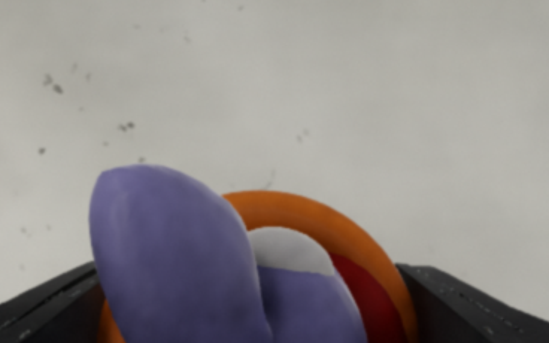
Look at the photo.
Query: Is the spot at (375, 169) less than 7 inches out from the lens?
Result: no
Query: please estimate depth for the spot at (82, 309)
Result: It's about 11 centimetres away.
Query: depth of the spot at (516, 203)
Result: 23 centimetres.
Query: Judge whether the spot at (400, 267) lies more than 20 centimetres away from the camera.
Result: no
